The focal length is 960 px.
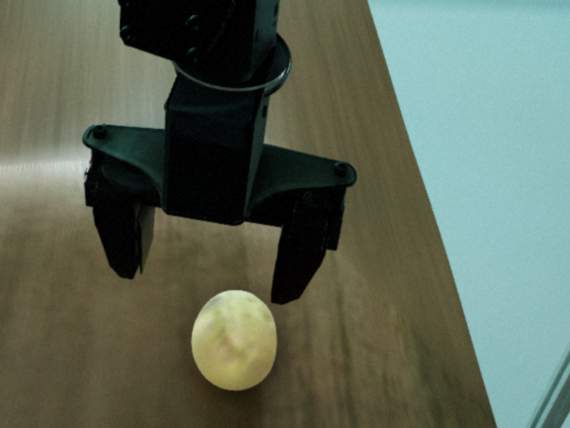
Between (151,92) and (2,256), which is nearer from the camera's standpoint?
(2,256)

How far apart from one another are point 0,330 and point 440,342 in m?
0.207

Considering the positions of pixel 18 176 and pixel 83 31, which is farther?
pixel 83 31

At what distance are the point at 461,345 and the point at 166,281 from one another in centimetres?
14.7

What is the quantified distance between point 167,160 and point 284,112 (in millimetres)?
265

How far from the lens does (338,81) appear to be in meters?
0.600

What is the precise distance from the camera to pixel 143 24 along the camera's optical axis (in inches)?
11.82

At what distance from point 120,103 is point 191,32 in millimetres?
275

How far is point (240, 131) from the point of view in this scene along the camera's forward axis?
0.984 feet

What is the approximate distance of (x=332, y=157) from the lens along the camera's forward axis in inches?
21.61

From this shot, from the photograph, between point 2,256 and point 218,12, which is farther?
point 2,256

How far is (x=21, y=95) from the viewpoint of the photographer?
558 millimetres

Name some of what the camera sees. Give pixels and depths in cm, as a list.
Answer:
- yellow potato (246, 336): 41.3 cm

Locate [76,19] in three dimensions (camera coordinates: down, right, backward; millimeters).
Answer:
(-125, -133, -617)

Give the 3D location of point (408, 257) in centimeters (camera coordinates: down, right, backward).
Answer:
(2.3, 6.4, -49.9)

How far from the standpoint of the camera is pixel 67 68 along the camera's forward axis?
0.580 metres

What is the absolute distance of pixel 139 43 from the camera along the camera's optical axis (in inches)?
12.40

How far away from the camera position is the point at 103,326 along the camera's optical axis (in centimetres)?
44.8
